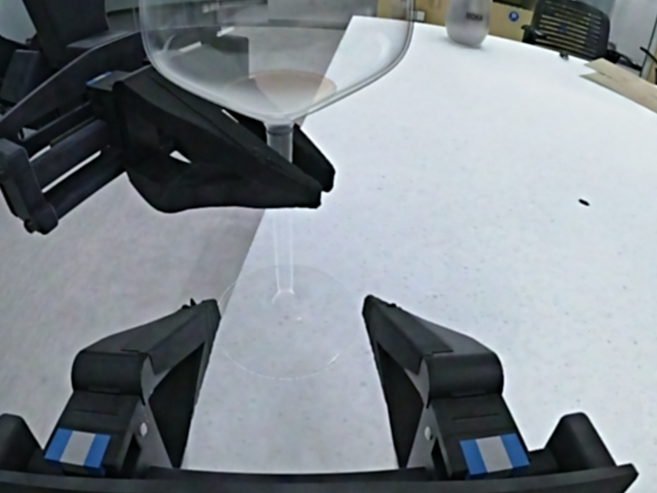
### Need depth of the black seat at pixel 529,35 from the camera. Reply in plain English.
It's 160.2cm away.

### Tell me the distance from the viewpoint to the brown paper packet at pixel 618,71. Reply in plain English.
The brown paper packet at pixel 618,71 sits about 78.6cm away.

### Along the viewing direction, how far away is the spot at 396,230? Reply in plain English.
28.0cm.

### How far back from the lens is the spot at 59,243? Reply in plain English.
About 157.6cm from the camera.

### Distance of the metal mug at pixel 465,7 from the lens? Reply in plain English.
Its depth is about 65.0cm.

